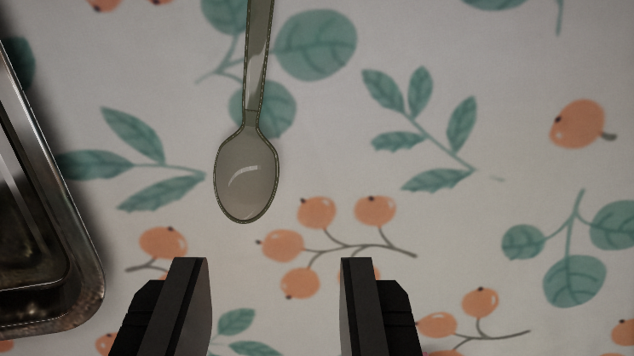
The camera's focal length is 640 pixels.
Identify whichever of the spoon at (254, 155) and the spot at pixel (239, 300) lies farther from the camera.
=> The spot at pixel (239, 300) sits farther back.
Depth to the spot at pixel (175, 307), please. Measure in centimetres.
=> Depth: 12.4 cm.
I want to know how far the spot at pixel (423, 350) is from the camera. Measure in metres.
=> Close to 0.367 m.
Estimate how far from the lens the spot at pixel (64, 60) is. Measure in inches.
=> Its depth is about 11.1 in.
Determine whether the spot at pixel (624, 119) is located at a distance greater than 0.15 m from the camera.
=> Yep.
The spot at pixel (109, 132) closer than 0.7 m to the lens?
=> Yep.
